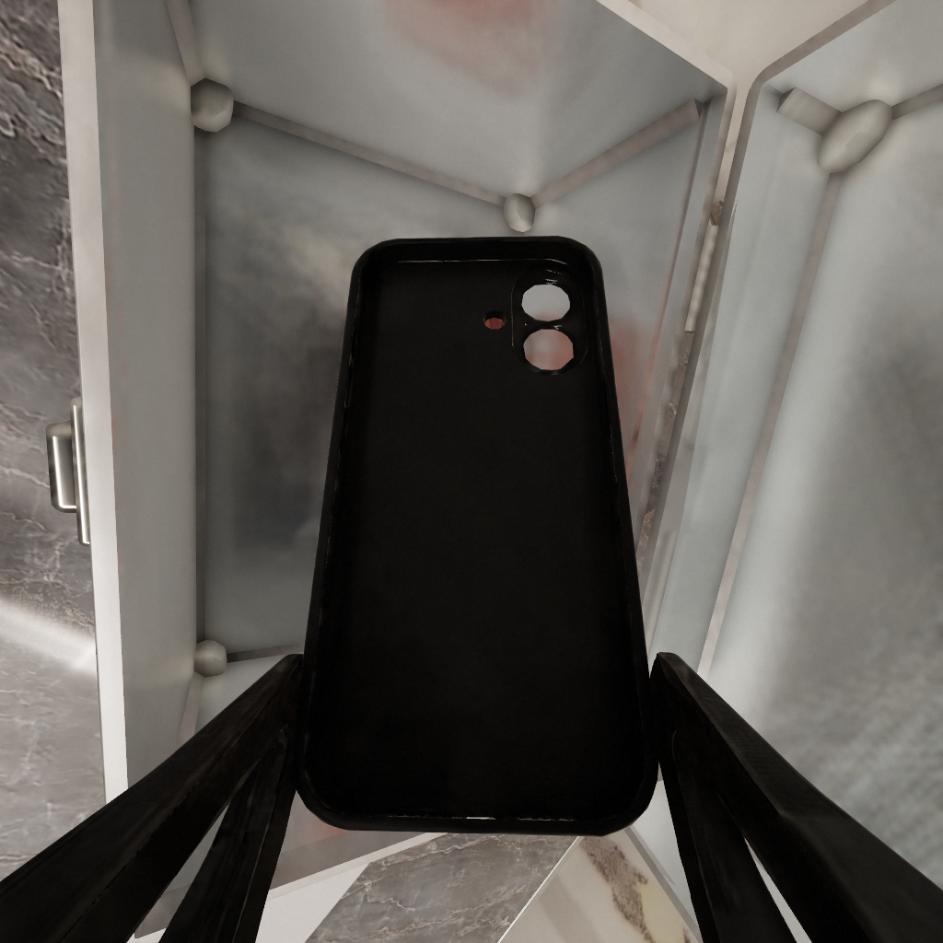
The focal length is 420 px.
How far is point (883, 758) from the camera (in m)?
0.120
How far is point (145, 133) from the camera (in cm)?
9.9
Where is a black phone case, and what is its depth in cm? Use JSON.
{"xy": [523, 718], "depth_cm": 9.6}
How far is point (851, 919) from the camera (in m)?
0.043
